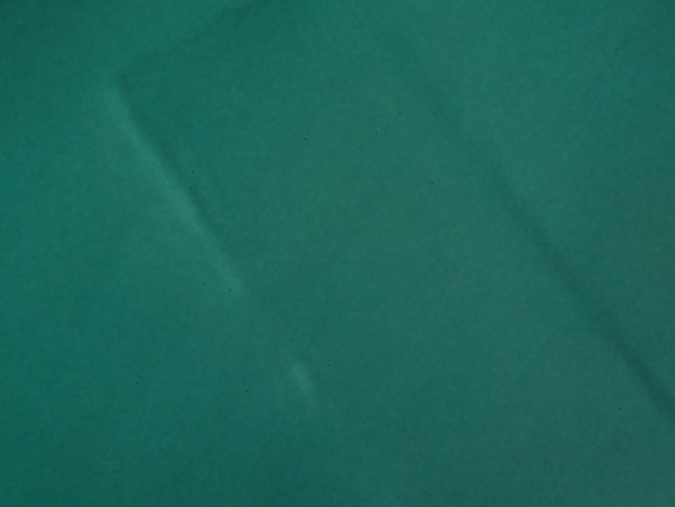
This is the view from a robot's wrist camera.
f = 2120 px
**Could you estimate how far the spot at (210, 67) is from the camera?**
17.3 inches

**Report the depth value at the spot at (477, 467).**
15.7 inches

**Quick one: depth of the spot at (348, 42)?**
17.3 inches

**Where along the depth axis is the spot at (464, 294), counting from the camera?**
16.2 inches

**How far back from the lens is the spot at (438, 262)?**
16.4 inches

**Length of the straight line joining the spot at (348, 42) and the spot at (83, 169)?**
2.3 inches

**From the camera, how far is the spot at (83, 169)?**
17.0 inches

